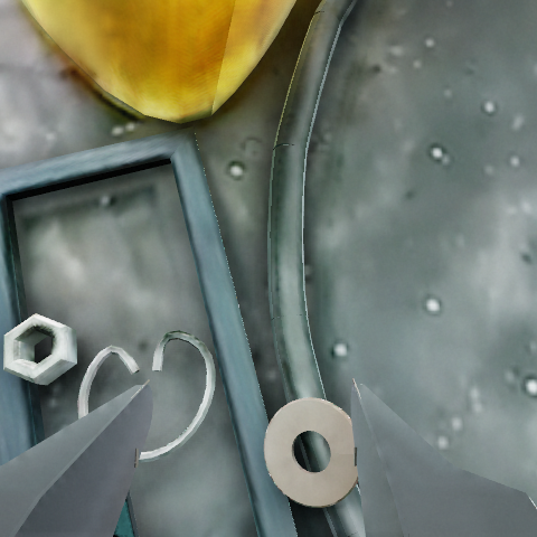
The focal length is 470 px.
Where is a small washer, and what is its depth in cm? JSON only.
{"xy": [279, 465], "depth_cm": 10.9}
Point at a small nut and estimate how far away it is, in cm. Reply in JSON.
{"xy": [62, 359], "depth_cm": 10.9}
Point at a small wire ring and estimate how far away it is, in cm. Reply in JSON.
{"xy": [170, 446], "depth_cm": 11.0}
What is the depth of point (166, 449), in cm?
11.0
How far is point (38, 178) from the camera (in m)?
0.132
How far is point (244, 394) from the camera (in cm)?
11.6
